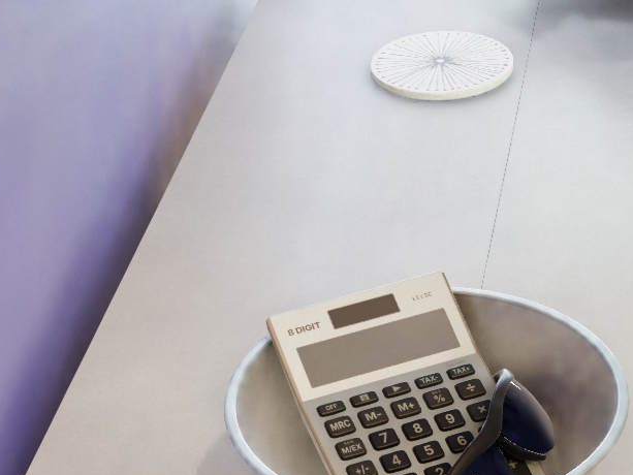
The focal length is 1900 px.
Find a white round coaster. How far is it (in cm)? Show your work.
Location: (480, 68)
Edges: (369, 65), (513, 65)
Size in the image = 513 - 369 = 144 px
Actual size: about 10.4 cm
Distance from the camera = focal length * actual size / size in the image = 1900 * 10.4 / 144 = 137.2 cm
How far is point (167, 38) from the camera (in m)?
1.374
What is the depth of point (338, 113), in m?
1.345
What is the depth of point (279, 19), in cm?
148.4
